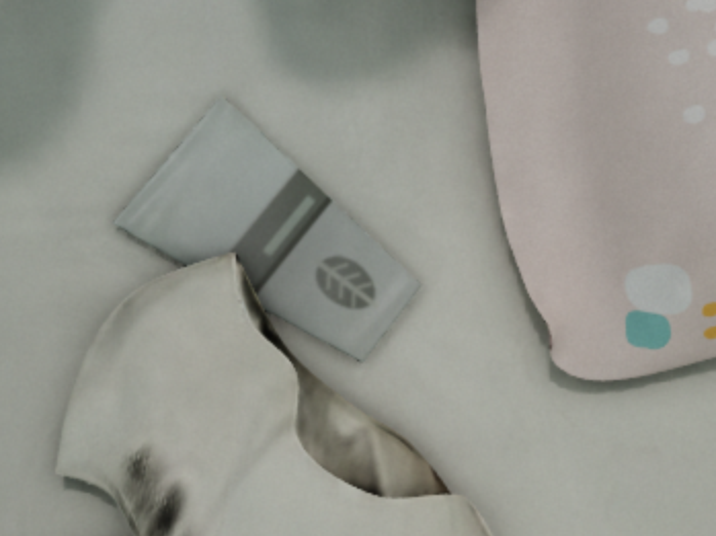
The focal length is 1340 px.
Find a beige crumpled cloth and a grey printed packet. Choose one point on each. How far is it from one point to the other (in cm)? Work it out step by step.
Beige crumpled cloth: at (341, 518), depth ≈ 90.3 cm
Grey printed packet: at (208, 204), depth ≈ 98.8 cm
Offset in the image plane ≈ 23.1 cm
Depth offset = 98.8 - 90.3 = 8.5 cm
Total distance = sqrt(offset in the image plane^2 + depth offset^2) = sqrt(23.1^2 + 8.5^2) = 24.6 cm
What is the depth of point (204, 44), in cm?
102.5
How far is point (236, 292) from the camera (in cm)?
94.8
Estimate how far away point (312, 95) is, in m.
1.022
